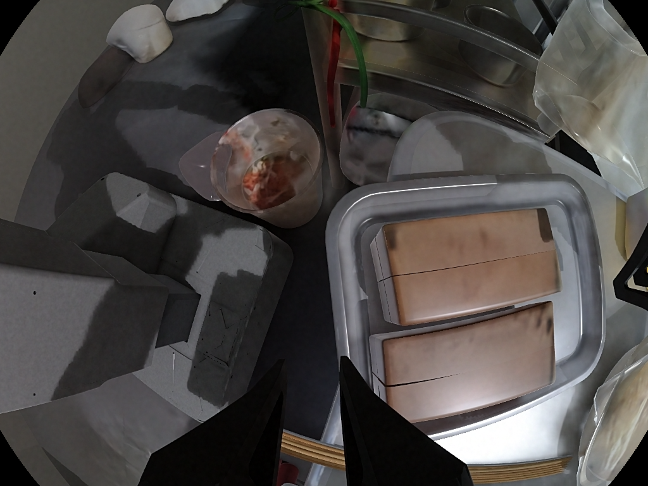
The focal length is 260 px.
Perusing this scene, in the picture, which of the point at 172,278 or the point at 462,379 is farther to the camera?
the point at 172,278

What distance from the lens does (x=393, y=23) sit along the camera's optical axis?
26.4 cm

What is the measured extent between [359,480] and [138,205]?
1.859ft

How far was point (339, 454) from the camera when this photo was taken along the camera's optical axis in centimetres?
15.7

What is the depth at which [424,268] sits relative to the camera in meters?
0.128

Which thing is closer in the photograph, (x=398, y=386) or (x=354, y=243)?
(x=398, y=386)

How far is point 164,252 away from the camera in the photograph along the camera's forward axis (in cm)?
54.0

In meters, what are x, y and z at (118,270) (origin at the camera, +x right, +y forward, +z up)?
(-0.328, 0.319, -0.044)

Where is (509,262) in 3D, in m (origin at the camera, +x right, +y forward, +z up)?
(0.108, 0.123, -0.012)

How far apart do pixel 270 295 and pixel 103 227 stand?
40.5cm

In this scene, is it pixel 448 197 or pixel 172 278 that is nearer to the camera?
pixel 448 197

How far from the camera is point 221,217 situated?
1.768ft

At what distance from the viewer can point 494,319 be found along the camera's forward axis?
12.4 centimetres

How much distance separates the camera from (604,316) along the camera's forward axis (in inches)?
4.91

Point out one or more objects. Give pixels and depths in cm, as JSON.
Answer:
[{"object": "brown rectangular block", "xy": [438, 305], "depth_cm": 12.5}]

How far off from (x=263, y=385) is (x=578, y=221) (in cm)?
27.6

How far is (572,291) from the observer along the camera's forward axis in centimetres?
15.3

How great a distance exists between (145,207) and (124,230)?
6.9cm
